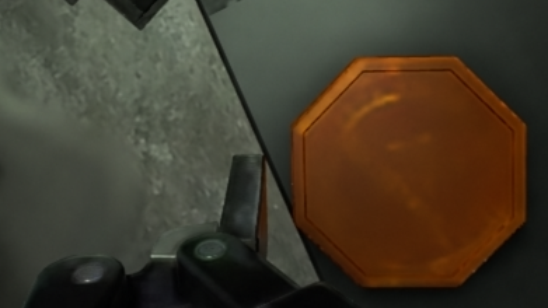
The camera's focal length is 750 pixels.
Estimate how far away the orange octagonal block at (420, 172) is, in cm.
20.2
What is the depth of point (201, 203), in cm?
104.2
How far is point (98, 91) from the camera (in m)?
1.036
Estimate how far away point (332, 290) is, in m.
0.100
